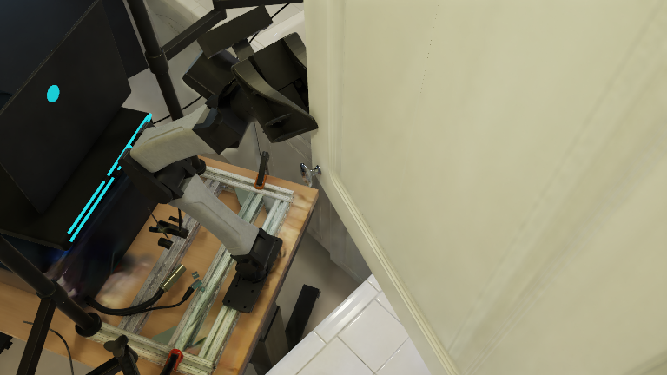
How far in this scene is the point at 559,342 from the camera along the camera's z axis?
256 mm

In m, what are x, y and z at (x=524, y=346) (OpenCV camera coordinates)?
(0.113, 0.094, 0.291)

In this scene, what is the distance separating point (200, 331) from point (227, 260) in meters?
0.170

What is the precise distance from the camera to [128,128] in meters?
1.152

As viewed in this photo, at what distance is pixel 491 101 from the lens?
23.4 cm

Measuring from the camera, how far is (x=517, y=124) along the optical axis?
0.224m

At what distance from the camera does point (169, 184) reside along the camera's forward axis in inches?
34.75

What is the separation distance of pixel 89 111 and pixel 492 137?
40.66 inches

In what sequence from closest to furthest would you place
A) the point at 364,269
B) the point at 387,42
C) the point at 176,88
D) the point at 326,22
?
the point at 387,42 < the point at 326,22 < the point at 364,269 < the point at 176,88

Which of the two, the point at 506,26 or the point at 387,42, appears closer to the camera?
the point at 506,26

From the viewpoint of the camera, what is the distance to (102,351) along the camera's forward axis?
1.095 m

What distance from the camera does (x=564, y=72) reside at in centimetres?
18.7

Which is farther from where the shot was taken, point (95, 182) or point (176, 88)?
point (176, 88)

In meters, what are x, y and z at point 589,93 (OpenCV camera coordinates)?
(0.094, -0.034, 0.180)

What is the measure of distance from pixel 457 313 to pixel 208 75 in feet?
1.422

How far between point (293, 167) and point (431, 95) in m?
1.501

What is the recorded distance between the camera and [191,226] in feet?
4.056
